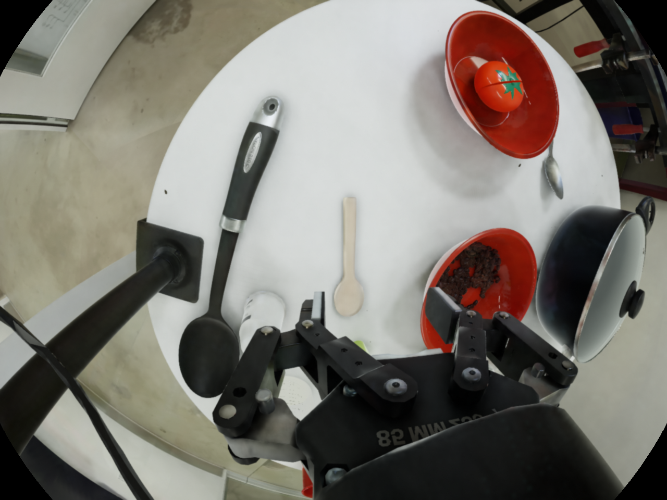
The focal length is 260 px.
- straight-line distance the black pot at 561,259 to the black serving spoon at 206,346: 48 centimetres.
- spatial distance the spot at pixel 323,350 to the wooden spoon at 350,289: 19 centimetres.
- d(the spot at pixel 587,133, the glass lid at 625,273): 24 centimetres.
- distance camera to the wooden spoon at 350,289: 27 centimetres.
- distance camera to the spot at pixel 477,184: 26 centimetres.
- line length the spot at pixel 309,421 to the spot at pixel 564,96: 49 centimetres.
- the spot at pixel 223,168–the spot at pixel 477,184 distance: 27 centimetres.
